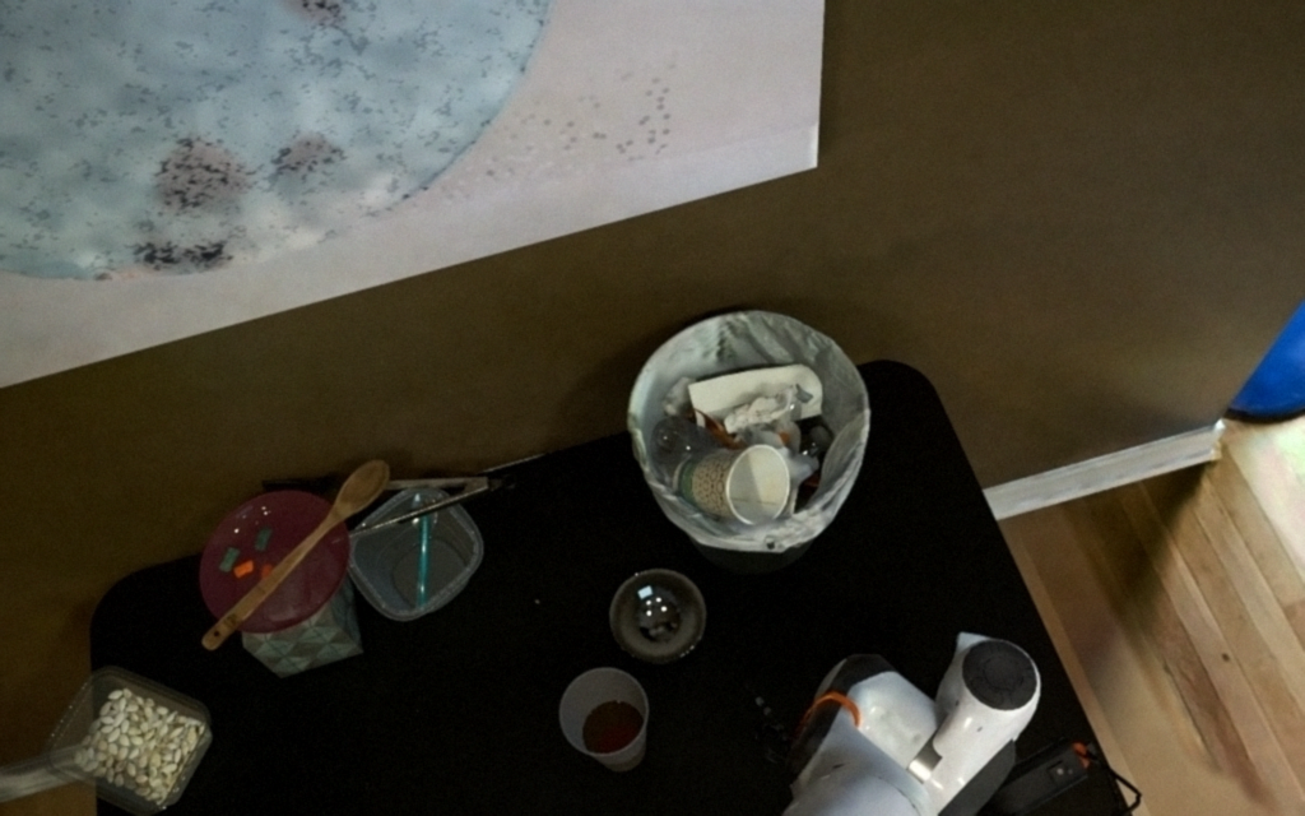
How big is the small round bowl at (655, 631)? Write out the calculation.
Actual size ≈ 11.9 cm
Edge pixels: (657, 568), (657, 664)
Apparent size = 664 − 568 = 96 px
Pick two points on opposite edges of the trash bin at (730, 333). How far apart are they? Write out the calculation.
Actual size ≈ 28.8 cm
Edge pixels: (670, 339), (832, 519)
Apparent size = √((832 − 670)² + (519 − 339)²) = 242 px
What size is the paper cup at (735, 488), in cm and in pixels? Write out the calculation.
Actual size ≈ 12.0 cm
Edge pixels: (683, 498), (788, 478)
Apparent size = √((788 − 683)² + (498 − 478)²) = 107 px
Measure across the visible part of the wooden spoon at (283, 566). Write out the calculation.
Actual size ≈ 30.2 cm
Edge pixels: (204, 646), (386, 464)
Apparent size = √((386 − 204)² + (646 − 464)²) = 257 px
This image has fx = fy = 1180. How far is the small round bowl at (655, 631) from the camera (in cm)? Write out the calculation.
Distance from the camera = focal length × actual size ÷ apparent size = 1180 × 11.9 ÷ 96 = 146.3 cm
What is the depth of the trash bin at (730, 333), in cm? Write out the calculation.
Distance from the camera = focal length × actual size ÷ apparent size = 1180 × 28.8 ÷ 242 = 140.4 cm
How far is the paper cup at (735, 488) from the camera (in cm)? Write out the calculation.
Distance from the camera = focal length × actual size ÷ apparent size = 1180 × 12.0 ÷ 107 = 132.3 cm
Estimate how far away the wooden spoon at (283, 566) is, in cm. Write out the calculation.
Distance from the camera = focal length × actual size ÷ apparent size = 1180 × 30.2 ÷ 257 = 138.7 cm
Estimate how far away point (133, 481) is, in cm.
145.6
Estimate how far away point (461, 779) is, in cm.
145.6
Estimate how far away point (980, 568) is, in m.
1.53
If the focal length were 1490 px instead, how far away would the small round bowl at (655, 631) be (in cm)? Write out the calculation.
Distance from the camera = focal length × actual size ÷ apparent size = 1490 × 11.9 ÷ 96 = 184.7 cm
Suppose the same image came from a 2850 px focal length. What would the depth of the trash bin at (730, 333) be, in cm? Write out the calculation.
Distance from the camera = focal length × actual size ÷ apparent size = 2850 × 28.8 ÷ 242 = 339.2 cm
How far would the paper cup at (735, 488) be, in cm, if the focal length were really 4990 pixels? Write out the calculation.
Distance from the camera = focal length × actual size ÷ apparent size = 4990 × 12.0 ÷ 107 = 559.6 cm
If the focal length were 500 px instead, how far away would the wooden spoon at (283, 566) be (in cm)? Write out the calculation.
Distance from the camera = focal length × actual size ÷ apparent size = 500 × 30.2 ÷ 257 = 58.8 cm
